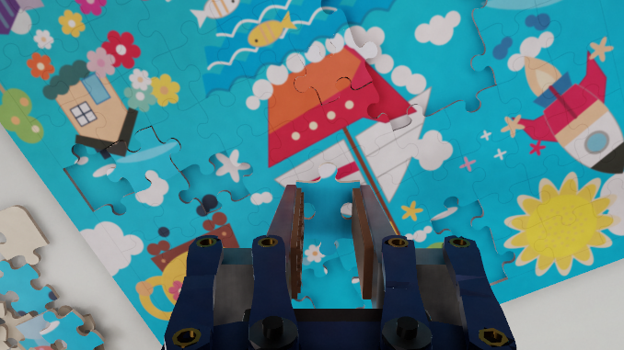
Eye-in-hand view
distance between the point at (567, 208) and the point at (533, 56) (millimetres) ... 86
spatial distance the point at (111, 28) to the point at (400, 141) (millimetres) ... 150
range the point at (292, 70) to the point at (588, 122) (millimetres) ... 151
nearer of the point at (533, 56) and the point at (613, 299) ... point at (533, 56)
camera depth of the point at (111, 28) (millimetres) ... 220
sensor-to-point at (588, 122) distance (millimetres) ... 233
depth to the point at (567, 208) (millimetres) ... 249
